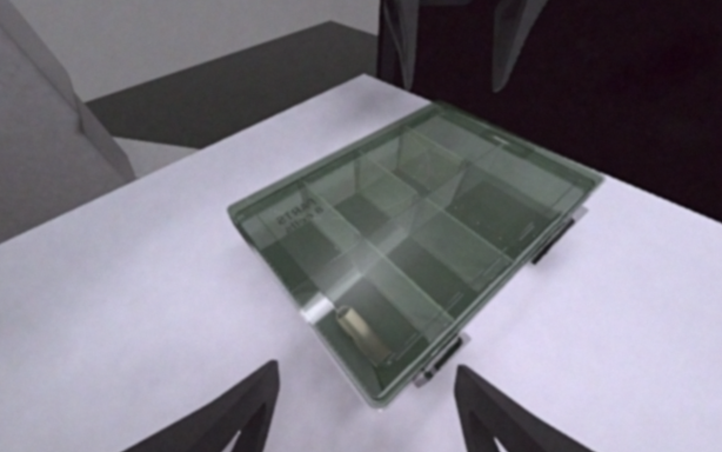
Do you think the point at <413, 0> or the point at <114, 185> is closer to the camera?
the point at <413, 0>
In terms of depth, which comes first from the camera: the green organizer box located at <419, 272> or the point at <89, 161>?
the green organizer box located at <419, 272>
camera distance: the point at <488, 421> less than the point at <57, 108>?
yep
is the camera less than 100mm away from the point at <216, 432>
yep
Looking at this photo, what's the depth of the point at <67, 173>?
303mm
